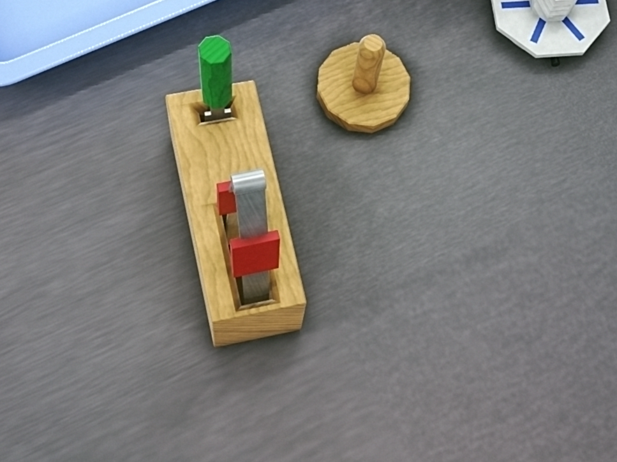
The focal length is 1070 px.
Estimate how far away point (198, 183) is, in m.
0.598
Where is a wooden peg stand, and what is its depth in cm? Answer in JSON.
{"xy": [358, 72], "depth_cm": 65.5}
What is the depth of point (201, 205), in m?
0.593
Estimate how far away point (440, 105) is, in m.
0.691
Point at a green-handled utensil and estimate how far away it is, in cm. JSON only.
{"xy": [215, 97], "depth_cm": 57.6}
